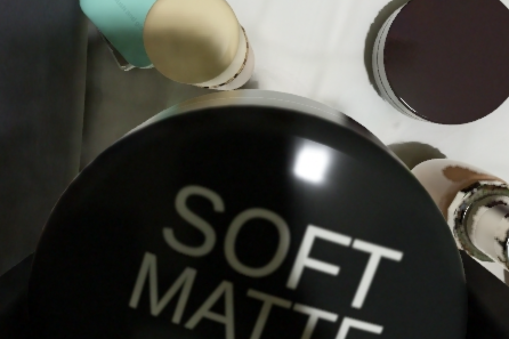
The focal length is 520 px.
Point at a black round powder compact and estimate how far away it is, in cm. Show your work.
Position in the image: (248, 312)
Endpoints: (29, 277), (465, 277)
Apparent span = 465 - 29 = 436 px
Real span ≈ 7.2 cm
Depth = focal length × real span / apparent span = 520 × 7.2 / 436 = 8.6 cm
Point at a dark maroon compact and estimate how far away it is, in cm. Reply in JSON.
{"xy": [437, 72], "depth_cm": 27.3}
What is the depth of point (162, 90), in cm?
31.0
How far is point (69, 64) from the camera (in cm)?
27.4
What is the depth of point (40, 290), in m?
0.088
